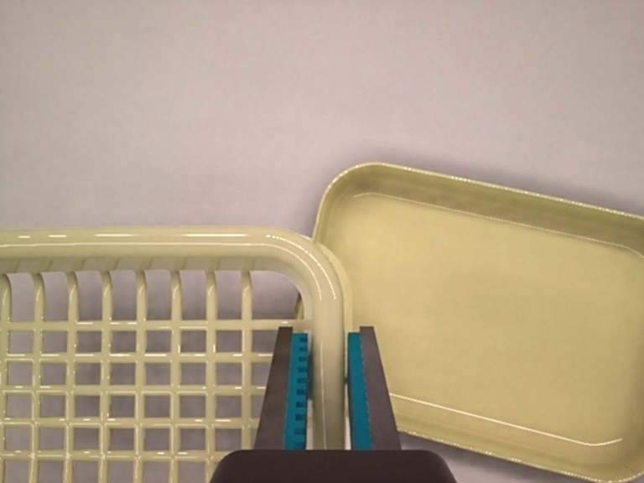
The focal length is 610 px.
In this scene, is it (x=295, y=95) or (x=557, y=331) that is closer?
(x=557, y=331)

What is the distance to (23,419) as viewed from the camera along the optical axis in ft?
0.552

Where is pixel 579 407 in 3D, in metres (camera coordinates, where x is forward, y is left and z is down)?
(0.206, -0.087, 0.056)

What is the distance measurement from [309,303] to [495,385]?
3.54 inches

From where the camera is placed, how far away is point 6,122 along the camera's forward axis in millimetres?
243

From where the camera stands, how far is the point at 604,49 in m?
0.221

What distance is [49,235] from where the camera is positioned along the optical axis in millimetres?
156

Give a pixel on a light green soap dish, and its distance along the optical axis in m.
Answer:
[207,254], 0.154 m

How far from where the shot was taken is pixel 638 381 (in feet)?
0.666

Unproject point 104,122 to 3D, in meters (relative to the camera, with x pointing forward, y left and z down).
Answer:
(0.238, 0.085, -0.047)

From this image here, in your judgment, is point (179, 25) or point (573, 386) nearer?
point (573, 386)

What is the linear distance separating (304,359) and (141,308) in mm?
54

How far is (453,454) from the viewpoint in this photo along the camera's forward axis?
21.1cm

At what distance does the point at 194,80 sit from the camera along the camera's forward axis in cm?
23.6

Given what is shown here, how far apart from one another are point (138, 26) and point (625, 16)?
0.602 ft

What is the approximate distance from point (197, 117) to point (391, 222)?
0.277 feet

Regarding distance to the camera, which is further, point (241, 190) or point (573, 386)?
point (241, 190)

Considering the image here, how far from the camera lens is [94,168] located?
23.7 cm
